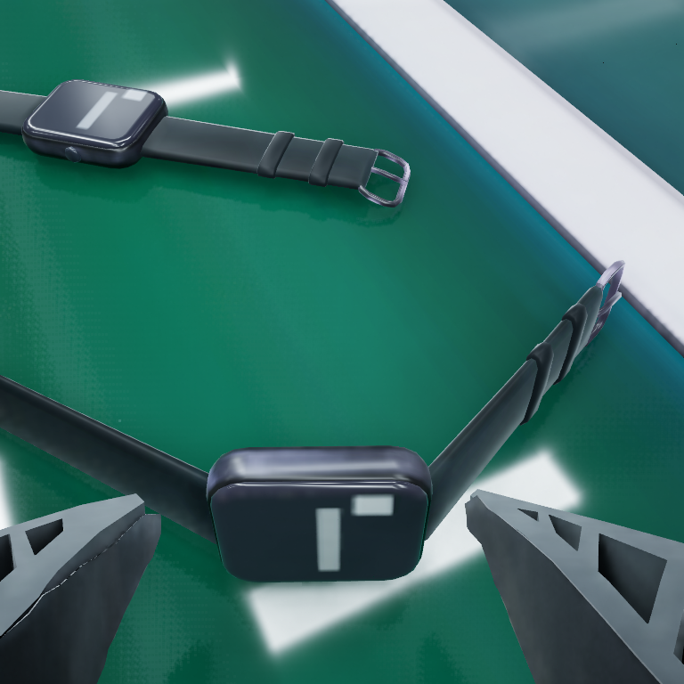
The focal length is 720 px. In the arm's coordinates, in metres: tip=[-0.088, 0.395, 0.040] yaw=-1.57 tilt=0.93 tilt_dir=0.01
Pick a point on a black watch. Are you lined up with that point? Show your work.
Black watch: pixel (101, 109)
Where the gripper would land if lowered straight down: (314, 596)
Error right in the picture ~ -0.073 m
Error up in the picture ~ 0.161 m
Picture right, in the arm's axes = (cos(yaw), sin(yaw)) = (cos(-1.57), sin(-1.57)) = (0.001, -1.000)
Picture up, in the arm's axes = (-sin(yaw), cos(yaw)) = (1.000, 0.001)
Move = error right * picture right + error up * picture up = -0.073 * (0.001, -1.000) + 0.161 * (1.000, 0.001) = (0.161, 0.073) m
Target = tip + move = (-0.088, 0.395) + (0.161, 0.073) = (0.073, 0.468) m
Distance to move = sqrt(0.161**2 + 0.073**2) = 0.177 m
Lined up (within 0.02 m)? 0.177 >= 0.02, so no
